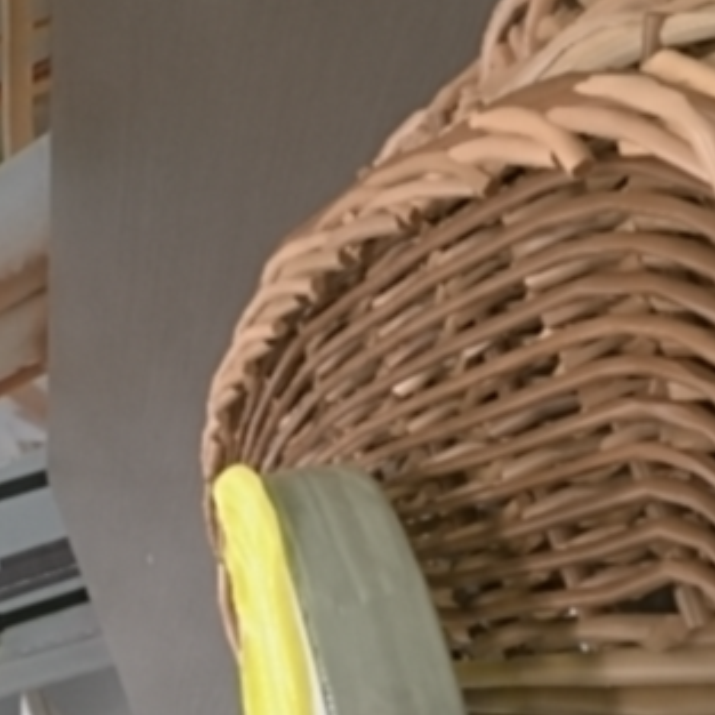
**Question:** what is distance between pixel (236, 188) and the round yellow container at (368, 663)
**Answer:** 308 mm

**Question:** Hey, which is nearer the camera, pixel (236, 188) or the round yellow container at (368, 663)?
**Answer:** The round yellow container at (368, 663)

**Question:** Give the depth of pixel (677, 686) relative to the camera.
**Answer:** 154 mm

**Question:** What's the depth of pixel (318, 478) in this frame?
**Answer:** 173 mm

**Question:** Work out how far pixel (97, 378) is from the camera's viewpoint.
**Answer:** 725 mm

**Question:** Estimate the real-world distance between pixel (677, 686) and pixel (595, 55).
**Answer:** 79 mm

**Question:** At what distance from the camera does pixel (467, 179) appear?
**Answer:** 149 mm

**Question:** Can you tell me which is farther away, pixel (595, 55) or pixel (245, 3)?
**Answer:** Pixel (245, 3)

